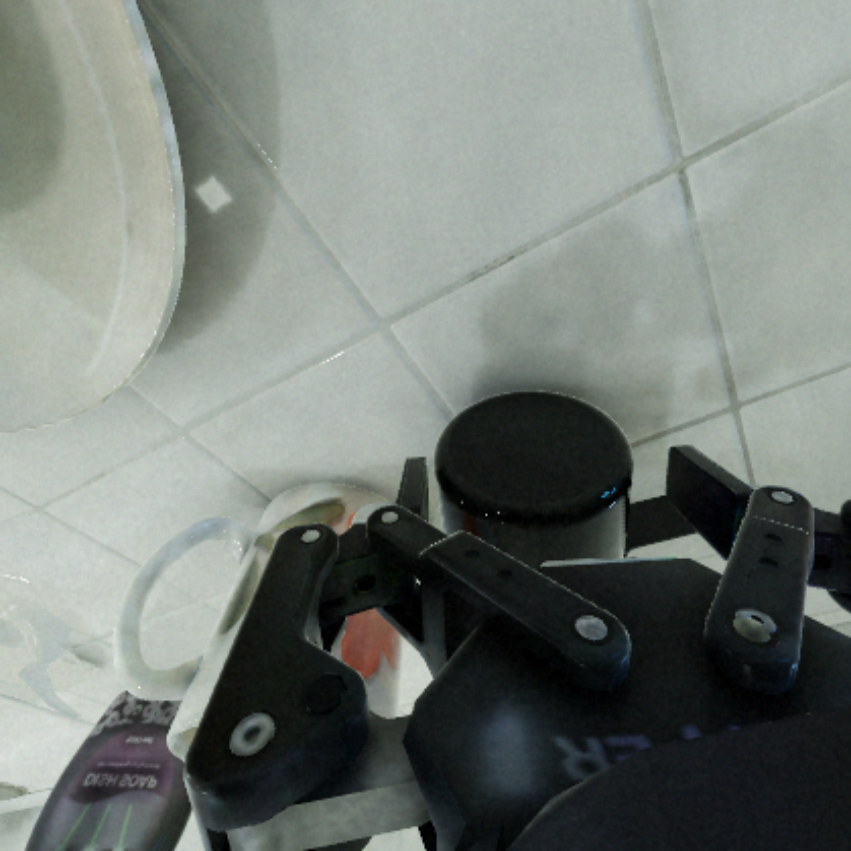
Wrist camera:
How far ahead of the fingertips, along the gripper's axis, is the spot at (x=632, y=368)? 1.9 cm.
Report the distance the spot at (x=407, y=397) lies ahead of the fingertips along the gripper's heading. 2.7 cm.
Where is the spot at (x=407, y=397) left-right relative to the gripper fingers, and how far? 5.3 cm to the left.
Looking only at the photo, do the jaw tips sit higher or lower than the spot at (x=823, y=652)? Higher.
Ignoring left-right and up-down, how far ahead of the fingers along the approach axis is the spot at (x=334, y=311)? 1.3 cm.
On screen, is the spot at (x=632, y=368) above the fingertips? Yes.
